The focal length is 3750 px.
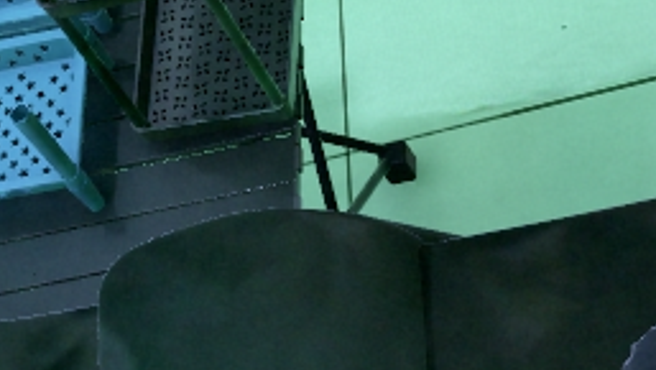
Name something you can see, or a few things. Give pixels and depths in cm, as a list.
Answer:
- long blue tube (49, 146): 365.9 cm

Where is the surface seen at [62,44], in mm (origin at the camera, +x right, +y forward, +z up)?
(-270, 3812, 143)

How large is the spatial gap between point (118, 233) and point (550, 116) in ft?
2.212

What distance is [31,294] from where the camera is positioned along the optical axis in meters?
3.740

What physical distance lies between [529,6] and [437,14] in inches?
4.45

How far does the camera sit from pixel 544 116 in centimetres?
421.9

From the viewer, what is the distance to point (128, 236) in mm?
3732

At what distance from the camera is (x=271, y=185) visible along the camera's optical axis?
3.698 metres

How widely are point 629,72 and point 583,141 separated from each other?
9.7cm

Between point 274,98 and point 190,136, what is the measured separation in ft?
0.401

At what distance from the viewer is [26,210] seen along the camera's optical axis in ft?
12.455

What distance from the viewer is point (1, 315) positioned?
3.742m

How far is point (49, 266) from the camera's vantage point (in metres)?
3.750

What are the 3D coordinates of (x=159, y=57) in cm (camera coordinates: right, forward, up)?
(-17.2, 381.7, 13.0)

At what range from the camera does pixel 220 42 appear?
3.797m
